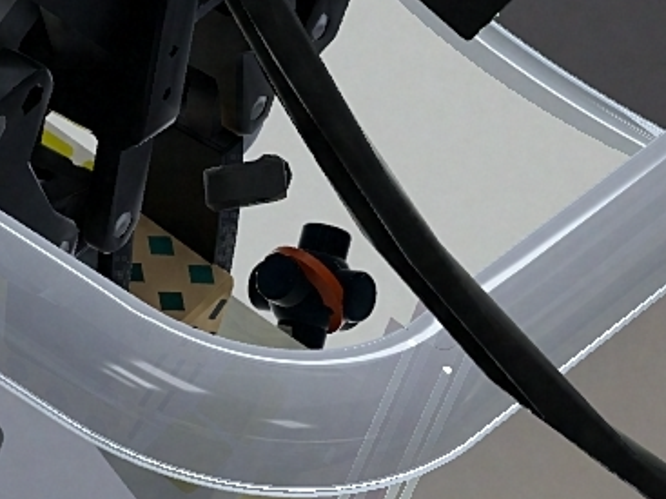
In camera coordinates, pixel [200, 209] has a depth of 972 millimeters.
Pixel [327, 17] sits 967 millimeters from the camera.
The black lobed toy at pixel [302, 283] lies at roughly 1116 millimeters from the camera.
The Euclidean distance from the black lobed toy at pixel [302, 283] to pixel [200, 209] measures 146 millimeters.
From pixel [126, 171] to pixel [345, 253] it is 207 millimeters.
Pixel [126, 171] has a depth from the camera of 925 millimeters.
